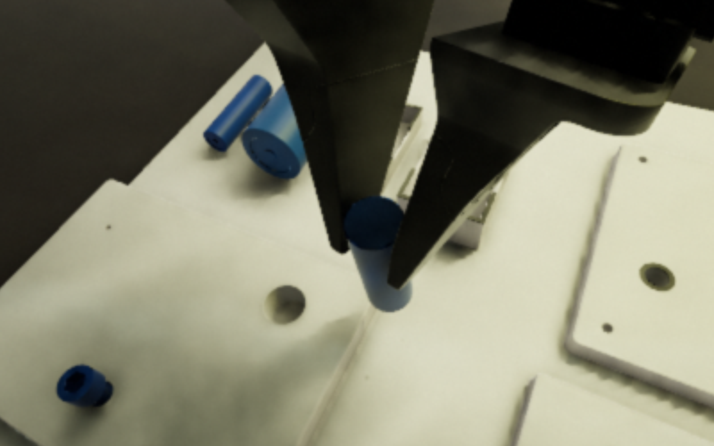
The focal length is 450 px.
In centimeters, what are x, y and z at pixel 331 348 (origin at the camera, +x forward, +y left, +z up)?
(16.3, 0.9, -4.7)

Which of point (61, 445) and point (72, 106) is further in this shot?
point (72, 106)

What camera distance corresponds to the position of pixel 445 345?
6.83 inches

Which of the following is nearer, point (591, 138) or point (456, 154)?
point (456, 154)

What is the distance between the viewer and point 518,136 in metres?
0.069

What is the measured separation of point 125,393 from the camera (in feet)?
0.524

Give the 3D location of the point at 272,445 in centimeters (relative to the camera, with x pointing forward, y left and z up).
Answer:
(14.5, 2.8, -7.4)

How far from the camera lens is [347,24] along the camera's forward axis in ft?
0.305

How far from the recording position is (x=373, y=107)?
11.2cm

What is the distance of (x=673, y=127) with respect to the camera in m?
0.230

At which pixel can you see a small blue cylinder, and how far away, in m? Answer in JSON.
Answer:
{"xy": [372, 261], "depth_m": 0.117}

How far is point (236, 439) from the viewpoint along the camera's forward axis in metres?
0.147

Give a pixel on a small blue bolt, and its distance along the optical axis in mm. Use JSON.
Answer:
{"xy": [81, 389], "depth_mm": 147}

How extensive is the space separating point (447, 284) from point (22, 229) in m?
0.222

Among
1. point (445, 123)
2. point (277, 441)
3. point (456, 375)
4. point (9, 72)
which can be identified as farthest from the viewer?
point (9, 72)

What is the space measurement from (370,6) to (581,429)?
142 mm

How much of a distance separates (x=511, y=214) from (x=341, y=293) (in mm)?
89

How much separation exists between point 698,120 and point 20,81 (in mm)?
422

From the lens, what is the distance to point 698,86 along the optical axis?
0.835 feet
